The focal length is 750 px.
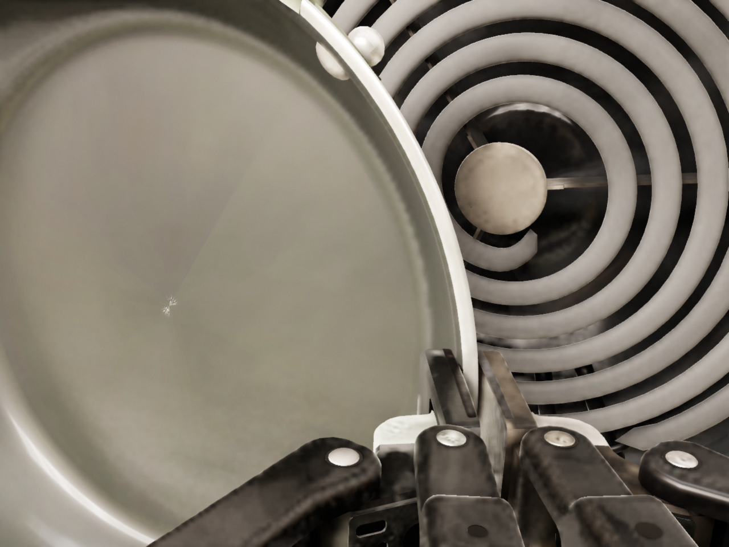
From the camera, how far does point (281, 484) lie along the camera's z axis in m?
0.108

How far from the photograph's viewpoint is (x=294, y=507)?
4.06 inches

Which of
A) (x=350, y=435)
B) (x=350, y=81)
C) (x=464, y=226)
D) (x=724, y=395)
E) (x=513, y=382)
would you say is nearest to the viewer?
(x=513, y=382)

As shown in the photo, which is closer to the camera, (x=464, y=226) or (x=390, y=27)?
(x=390, y=27)

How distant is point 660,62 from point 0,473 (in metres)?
0.246

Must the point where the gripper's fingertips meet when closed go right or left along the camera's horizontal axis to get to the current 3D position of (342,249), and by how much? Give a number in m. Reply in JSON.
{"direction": "left", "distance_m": 0.026}

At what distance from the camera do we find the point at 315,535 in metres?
0.116

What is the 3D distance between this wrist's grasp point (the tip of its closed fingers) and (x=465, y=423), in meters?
0.038

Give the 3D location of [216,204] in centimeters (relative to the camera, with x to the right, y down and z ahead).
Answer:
(-4.1, -1.9, 20.8)

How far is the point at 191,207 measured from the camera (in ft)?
0.693

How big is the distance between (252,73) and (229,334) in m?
0.074

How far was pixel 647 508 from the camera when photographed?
0.098m

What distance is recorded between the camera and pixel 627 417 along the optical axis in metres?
0.247

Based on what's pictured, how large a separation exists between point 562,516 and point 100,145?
0.564 ft

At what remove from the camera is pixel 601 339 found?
24.3 centimetres

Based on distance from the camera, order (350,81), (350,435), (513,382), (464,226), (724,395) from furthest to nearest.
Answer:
(464,226) > (724,395) > (350,435) > (350,81) > (513,382)

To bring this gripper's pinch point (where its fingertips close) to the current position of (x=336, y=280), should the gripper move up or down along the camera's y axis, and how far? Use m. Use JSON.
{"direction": "up", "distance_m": 0.025}

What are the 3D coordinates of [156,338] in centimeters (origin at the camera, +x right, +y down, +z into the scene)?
(-6.3, 2.0, 22.6)

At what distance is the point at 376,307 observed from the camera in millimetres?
196

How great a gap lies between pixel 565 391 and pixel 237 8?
0.161 metres

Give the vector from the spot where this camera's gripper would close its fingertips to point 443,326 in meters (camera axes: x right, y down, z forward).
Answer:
(-0.001, -0.014, 0.012)

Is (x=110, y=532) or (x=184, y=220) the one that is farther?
(x=110, y=532)

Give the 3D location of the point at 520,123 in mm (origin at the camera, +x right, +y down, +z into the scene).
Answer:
(57, -55, 271)

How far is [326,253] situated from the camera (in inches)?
7.79

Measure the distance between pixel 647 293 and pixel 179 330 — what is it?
0.163 meters

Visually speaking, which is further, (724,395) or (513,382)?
(724,395)

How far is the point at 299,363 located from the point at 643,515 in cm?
12.5
